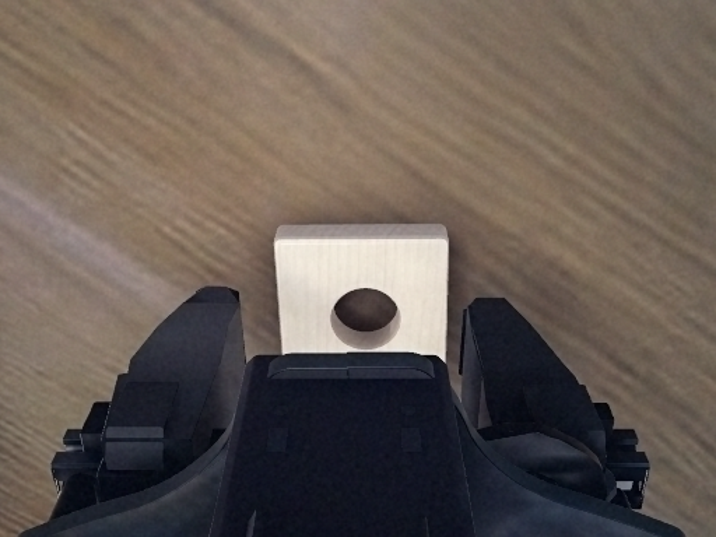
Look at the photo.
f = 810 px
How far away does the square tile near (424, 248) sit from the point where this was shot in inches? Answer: 7.8
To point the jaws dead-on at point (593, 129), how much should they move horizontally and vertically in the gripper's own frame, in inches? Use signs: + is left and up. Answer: -2.3, 1.4
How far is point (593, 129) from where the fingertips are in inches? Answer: 3.0
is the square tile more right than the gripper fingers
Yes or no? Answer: yes
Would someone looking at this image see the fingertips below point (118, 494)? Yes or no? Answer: no
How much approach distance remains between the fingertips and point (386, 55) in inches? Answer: 1.4
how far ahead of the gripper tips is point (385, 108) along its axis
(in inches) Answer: 1.4
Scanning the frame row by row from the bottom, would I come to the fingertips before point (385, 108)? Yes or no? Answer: yes
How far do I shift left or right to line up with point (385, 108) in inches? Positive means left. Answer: -0.3
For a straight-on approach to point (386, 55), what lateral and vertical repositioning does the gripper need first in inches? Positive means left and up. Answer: -0.3, 2.1
